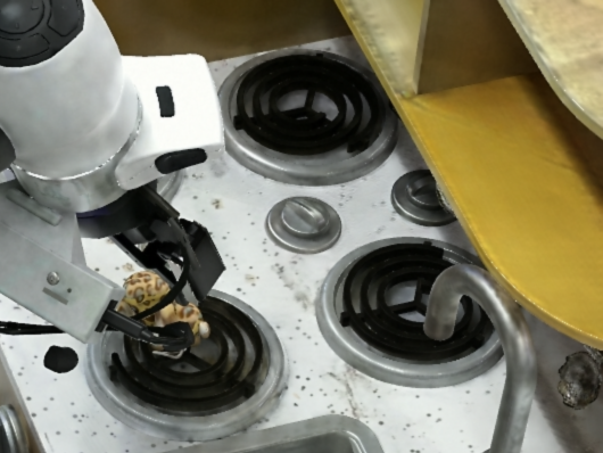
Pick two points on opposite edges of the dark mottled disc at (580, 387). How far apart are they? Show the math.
Real span ≈ 3.7 cm
Endpoints: (580, 351), (580, 409)
Span in the image = 409 - 351 = 58 px
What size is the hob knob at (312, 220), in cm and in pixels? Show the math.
Real span ≈ 3.5 cm
Endpoints: (281, 213), (329, 225)
Span in the image = sqrt((329 - 281)^2 + (225 - 213)^2) = 49 px
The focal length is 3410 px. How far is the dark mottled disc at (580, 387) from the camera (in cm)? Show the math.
Depth = focal length * real span / span in the image = 3410 * 3.7 / 58 = 217.5 cm
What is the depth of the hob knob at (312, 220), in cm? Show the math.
Depth = focal length * real span / span in the image = 3410 * 3.5 / 49 = 243.6 cm
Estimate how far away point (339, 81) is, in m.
2.461
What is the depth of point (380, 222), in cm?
238.8
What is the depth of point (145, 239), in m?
2.093
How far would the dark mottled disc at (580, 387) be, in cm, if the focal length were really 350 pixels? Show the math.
Depth = focal length * real span / span in the image = 350 * 3.7 / 58 = 22.3 cm
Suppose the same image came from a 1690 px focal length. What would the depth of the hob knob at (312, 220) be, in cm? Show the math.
Depth = focal length * real span / span in the image = 1690 * 3.5 / 49 = 120.7 cm
